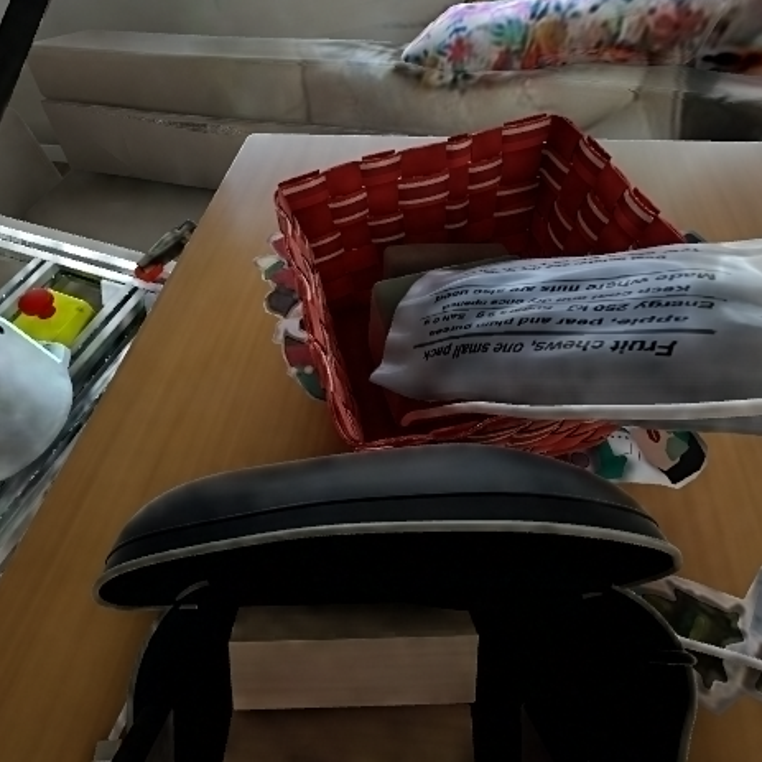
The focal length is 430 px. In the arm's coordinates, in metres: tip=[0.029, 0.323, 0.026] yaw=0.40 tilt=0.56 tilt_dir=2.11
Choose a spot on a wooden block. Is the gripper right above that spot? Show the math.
Wooden block: pixel (321, 642)
Where the gripper would land: (353, 699)
Error right in the picture: about -0.008 m
Error up in the picture: about 0.014 m
Picture right, in the arm's axes = (cos(yaw), sin(yaw)) = (cos(0.40), sin(0.40)) = (0.921, 0.389)
Picture up, in the arm's axes = (-sin(yaw), cos(yaw)) = (-0.389, 0.921)
Move = error right * picture right + error up * picture up = -0.008 * (0.921, 0.389) + 0.014 * (-0.389, 0.921) = (-0.013, 0.010) m
Target = tip + move = (0.029, 0.323) + (-0.013, 0.010) = (0.016, 0.333) m
Length of the move = sqrt((-0.013)^2 + 0.010^2) = 0.016 m
Lined up (within 0.02 m)? 0.016 < 0.02, so yes
